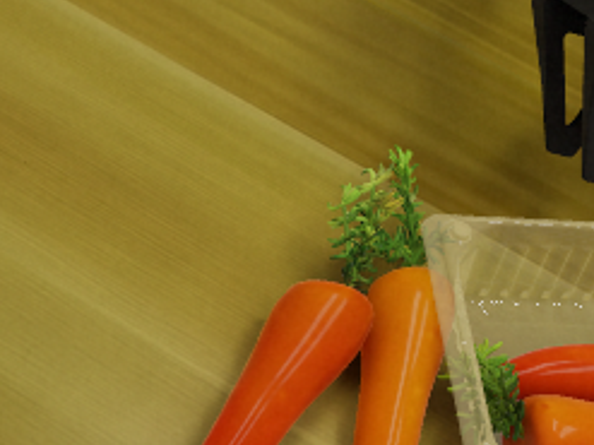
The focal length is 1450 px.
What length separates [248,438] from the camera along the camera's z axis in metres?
0.616

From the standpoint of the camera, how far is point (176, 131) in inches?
29.88

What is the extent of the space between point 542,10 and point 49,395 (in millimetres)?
292

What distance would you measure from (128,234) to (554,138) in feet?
0.702

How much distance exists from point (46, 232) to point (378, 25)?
0.251 m

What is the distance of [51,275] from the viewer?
0.686 m

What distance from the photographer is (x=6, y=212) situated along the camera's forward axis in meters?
0.704

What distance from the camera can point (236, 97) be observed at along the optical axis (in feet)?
2.569

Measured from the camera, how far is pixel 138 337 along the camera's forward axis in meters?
0.675

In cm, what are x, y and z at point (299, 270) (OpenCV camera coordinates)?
(0.1, 2.4, 71.8)

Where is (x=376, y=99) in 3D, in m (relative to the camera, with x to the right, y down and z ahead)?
(0.044, -0.068, 0.804)

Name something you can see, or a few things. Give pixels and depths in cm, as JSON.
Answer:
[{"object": "red-orange carrot", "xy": [311, 345], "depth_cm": 64.3}]

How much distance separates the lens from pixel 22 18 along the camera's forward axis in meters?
0.787

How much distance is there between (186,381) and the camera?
665mm

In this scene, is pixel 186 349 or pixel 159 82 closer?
pixel 186 349

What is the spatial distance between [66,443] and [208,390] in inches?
2.75

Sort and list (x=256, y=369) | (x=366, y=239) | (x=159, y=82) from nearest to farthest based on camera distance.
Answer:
(x=256, y=369) < (x=366, y=239) < (x=159, y=82)
